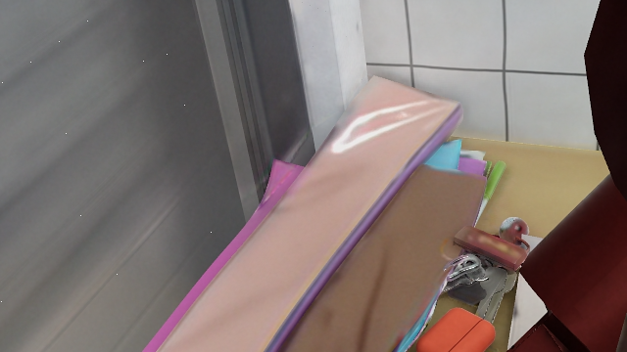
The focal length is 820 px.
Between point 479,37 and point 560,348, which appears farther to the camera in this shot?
point 479,37

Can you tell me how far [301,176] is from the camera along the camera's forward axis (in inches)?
31.30

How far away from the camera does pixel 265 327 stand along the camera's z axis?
0.634 meters

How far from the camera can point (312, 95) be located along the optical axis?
0.885m

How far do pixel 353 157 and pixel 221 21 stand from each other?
18.3 cm

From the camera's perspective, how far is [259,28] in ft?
2.555

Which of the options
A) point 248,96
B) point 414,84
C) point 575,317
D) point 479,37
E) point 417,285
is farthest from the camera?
point 414,84

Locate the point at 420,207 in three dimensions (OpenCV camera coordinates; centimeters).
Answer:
(9.7, 2.9, 74.6)

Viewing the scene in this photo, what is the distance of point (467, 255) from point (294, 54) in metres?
0.296

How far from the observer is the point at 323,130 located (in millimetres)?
906

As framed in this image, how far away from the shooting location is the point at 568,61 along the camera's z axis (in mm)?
815

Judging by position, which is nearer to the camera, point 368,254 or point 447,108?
point 368,254

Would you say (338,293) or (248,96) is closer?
(338,293)

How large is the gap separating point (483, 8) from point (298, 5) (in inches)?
7.27

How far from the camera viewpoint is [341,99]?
0.872 m

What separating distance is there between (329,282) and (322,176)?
0.139 meters

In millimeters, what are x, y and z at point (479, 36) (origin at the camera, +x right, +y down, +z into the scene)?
(169, -142, 838)

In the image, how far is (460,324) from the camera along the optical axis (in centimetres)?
63.2

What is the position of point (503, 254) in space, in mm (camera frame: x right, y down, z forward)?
(154, 64, 668)

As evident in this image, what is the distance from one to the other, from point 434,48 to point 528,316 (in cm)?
33.7

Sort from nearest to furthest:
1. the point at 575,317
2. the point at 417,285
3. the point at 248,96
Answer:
1. the point at 575,317
2. the point at 417,285
3. the point at 248,96

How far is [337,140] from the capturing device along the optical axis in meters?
0.830
